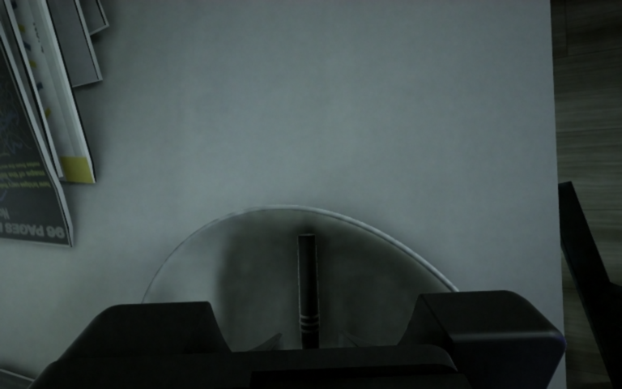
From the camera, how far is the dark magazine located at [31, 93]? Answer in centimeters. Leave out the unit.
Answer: 22.9
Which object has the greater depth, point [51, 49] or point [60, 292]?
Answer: point [60, 292]
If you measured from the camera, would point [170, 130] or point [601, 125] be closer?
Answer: point [170, 130]
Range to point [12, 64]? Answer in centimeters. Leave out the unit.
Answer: 21.9
